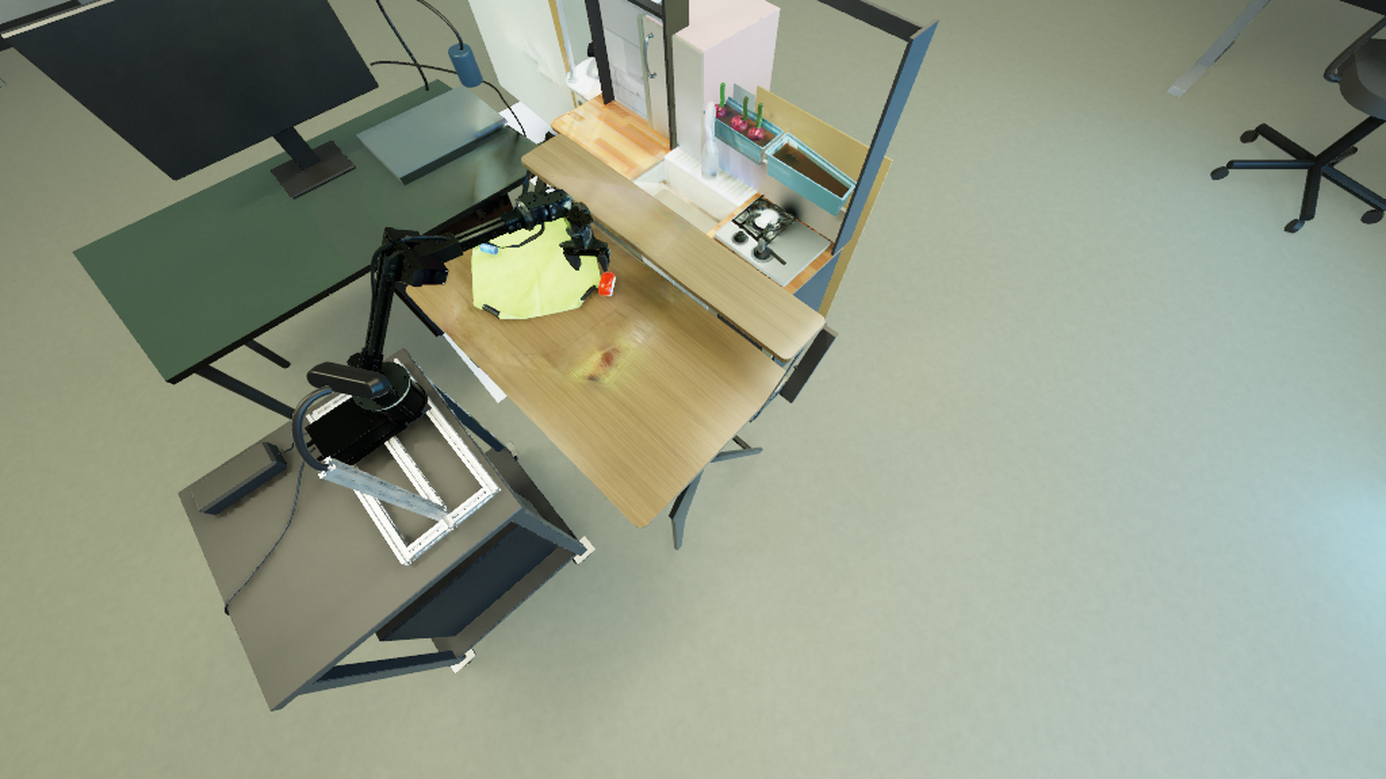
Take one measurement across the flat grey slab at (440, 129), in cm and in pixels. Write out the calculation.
Physical size ≈ 36.5 cm
Opposite edges: (379, 160), (489, 105)
Apparent size = sqrt((489 - 379)^2 + (160 - 105)^2) = 123 px
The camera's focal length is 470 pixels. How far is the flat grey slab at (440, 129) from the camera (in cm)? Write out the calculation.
Depth = focal length * physical size / apparent size = 470 * 36.5 / 123 = 139.5 cm
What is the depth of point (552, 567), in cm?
135.1
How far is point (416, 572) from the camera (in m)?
0.820
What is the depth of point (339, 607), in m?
0.797
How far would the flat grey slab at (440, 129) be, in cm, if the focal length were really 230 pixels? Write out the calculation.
Depth = focal length * physical size / apparent size = 230 * 36.5 / 123 = 68.3 cm
